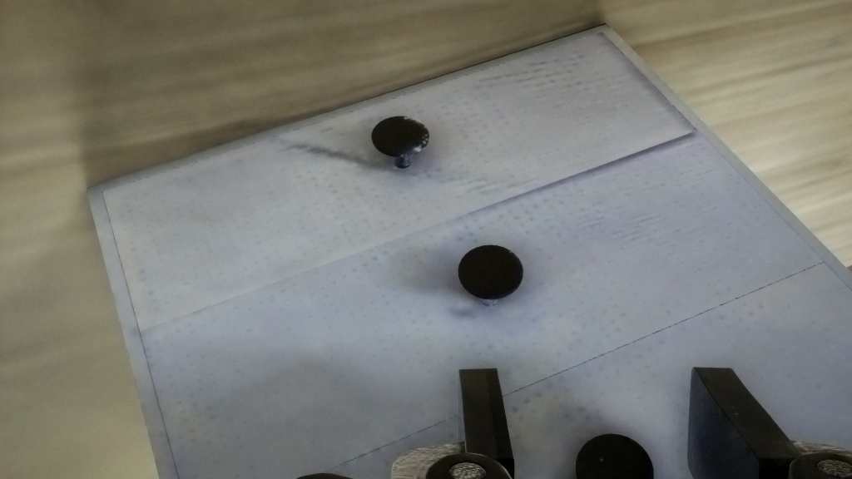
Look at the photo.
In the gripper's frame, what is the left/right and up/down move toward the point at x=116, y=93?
Left 11.3 cm, up 5.6 cm
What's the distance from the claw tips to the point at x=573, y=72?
12.6 cm
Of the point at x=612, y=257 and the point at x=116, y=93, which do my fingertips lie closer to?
The point at x=612, y=257
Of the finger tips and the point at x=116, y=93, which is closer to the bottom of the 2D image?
The finger tips
